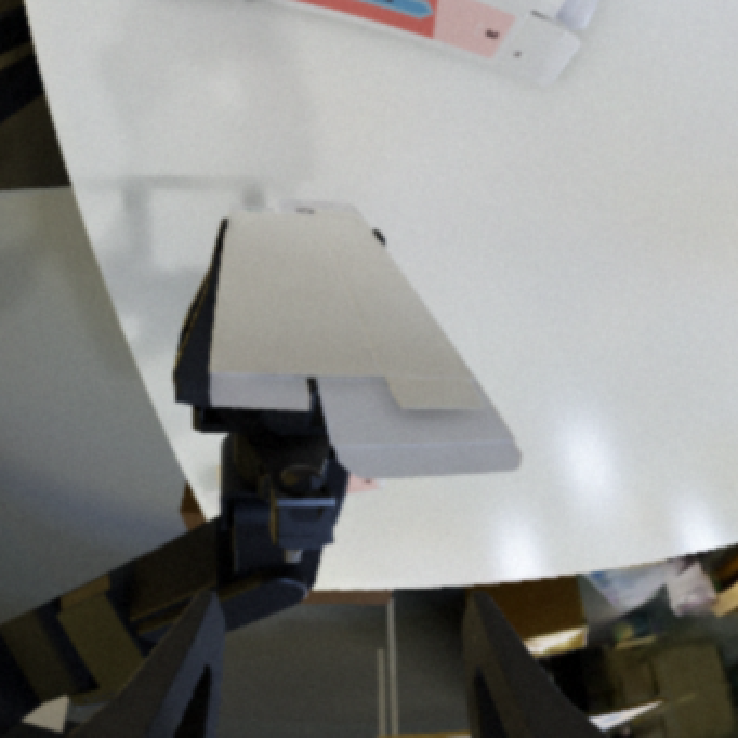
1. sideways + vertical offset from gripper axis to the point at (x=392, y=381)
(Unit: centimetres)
1.3 cm to the right, 1.8 cm up
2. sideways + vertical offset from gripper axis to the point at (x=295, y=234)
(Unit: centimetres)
2.5 cm to the left, 1.9 cm up
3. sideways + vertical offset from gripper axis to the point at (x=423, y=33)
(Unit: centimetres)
4.5 cm to the right, 11.8 cm up
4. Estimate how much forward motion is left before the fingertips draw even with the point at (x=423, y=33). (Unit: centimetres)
28.5 cm
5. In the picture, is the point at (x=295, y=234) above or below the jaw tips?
above
